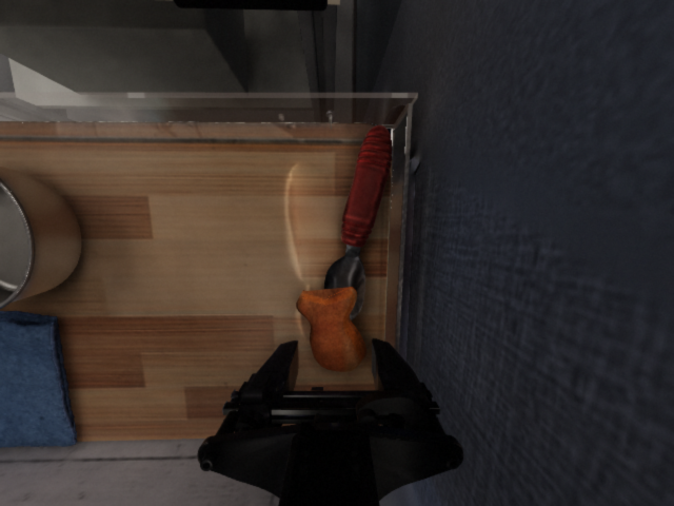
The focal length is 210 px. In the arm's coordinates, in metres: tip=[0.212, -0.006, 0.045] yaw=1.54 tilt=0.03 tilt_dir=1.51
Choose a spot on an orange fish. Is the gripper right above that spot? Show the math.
Orange fish: pixel (326, 346)
Going straight down, the gripper lands at: (334, 347)
Error right in the image ≈ -0.006 m
Error up in the image ≈ 0.001 m
Image right, in the arm's axes = (cos(yaw), sin(yaw)) = (cos(1.54), sin(1.54)) = (0.031, 1.000)
Image up, in the arm's axes = (-sin(yaw), cos(yaw)) = (-1.000, 0.031)
Move = error right × image right + error up × image up = -0.006 × (0.031, 1.000) + 0.001 × (-1.000, 0.031) = (-0.001, -0.006) m
Target = tip + move = (0.212, -0.006) + (-0.001, -0.006) = (0.211, -0.012) m
Distance to move = √((-0.001)² + (-0.006)²) = 0.006 m
Lined up (within 0.02 m)? 0.006 < 0.02, so yes
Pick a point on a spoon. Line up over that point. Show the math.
Spoon: pixel (357, 209)
Going straight down, the gripper lands at: (334, 347)
Error right in the image ≈ 0.015 m
Error up in the image ≈ 0.099 m
Image right, in the arm's axes = (cos(yaw), sin(yaw)) = (cos(1.54), sin(1.54)) = (0.031, 1.000)
Image up, in the arm's axes = (-sin(yaw), cos(yaw)) = (-1.000, 0.031)
Move = error right × image right + error up × image up = 0.015 × (0.031, 1.000) + 0.099 × (-1.000, 0.031) = (-0.099, 0.018) m
Target = tip + move = (0.212, -0.006) + (-0.099, 0.018) = (0.113, 0.012) m
Distance to move = √((-0.099)² + 0.018²) = 0.101 m
Lined up already (within 0.02 m)? 0.101 ≥ 0.02, so no
